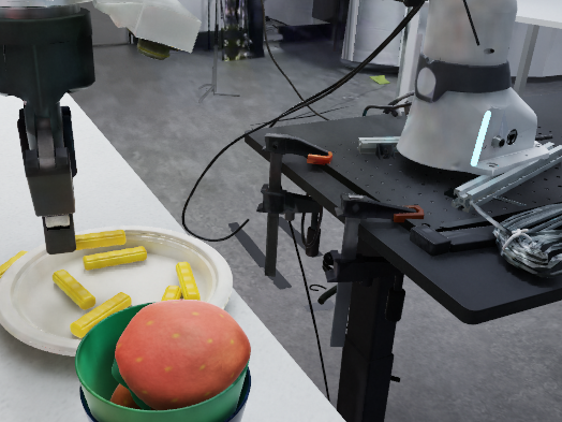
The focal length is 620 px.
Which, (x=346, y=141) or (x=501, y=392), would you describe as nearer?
(x=346, y=141)

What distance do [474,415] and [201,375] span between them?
153.1 cm

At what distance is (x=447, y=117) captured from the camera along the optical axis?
2.765 ft

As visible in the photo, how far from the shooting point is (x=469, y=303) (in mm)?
643

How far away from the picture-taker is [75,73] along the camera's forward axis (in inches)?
15.71

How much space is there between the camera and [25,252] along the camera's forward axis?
521 mm

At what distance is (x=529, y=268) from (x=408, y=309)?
4.511 feet

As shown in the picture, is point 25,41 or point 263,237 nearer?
point 25,41

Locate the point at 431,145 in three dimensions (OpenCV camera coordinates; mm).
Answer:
(207, -90, 862)

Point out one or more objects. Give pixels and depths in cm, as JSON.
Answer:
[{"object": "yellow toy fry", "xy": [80, 292], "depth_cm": 46.9}, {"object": "red toy fruit", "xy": [161, 364], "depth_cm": 25.4}]

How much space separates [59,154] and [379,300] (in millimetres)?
644

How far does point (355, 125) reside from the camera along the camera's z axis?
1.135 m

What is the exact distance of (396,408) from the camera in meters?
1.620

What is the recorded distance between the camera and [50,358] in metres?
0.420

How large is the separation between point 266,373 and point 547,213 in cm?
51.5

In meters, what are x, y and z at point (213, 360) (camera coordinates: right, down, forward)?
(-0.028, 0.063, 0.259)

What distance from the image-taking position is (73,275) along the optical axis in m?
0.507

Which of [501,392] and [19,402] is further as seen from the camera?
[501,392]
